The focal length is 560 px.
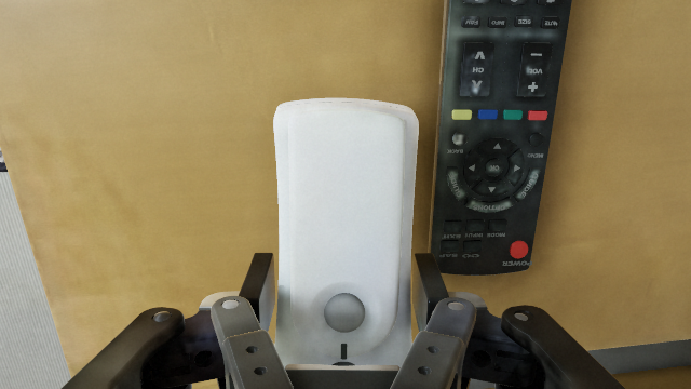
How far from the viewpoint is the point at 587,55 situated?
253 mm

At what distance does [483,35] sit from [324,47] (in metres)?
0.067

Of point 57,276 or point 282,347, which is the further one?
point 57,276

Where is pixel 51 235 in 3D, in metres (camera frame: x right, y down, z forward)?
(-0.140, 0.019, 0.267)

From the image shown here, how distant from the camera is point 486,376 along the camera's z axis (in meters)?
0.165

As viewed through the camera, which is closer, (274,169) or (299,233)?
(299,233)

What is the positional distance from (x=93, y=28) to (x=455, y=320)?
0.624 feet

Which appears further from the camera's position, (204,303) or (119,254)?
(119,254)

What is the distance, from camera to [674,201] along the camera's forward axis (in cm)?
28.0

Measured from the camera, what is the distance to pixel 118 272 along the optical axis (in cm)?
27.6

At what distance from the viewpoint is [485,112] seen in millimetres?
233

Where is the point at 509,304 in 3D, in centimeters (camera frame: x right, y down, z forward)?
(8.6, 5.7, 29.4)

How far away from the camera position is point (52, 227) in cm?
26.6

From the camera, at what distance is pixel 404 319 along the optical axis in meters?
0.195

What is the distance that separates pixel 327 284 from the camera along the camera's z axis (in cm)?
18.6

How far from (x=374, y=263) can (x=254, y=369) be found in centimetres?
6.4

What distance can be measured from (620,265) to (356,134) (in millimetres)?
186
